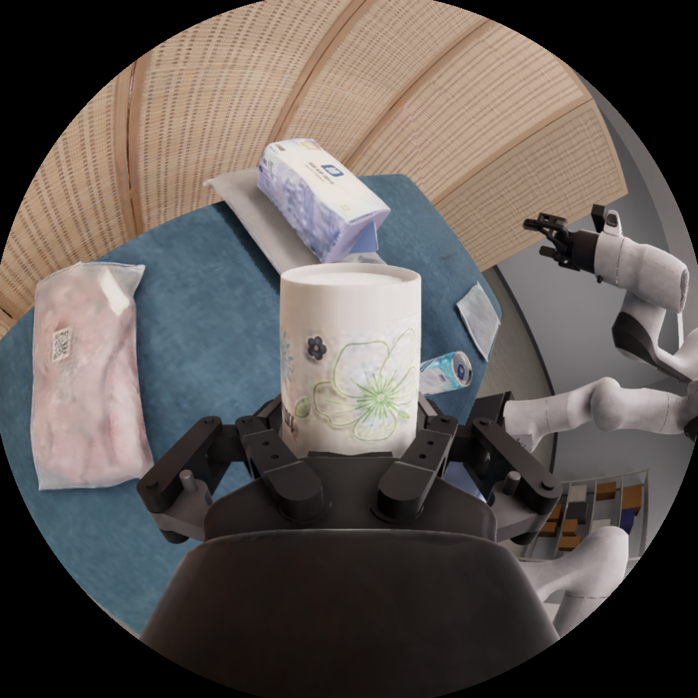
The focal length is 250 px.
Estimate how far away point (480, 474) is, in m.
0.089
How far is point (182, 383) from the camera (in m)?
0.259
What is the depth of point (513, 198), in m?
0.891
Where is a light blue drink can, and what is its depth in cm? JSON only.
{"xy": [455, 368], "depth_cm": 32.6}
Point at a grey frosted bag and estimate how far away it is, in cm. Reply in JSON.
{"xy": [252, 210], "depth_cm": 33.9}
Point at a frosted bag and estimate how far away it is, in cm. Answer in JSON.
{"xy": [88, 382], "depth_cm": 15.5}
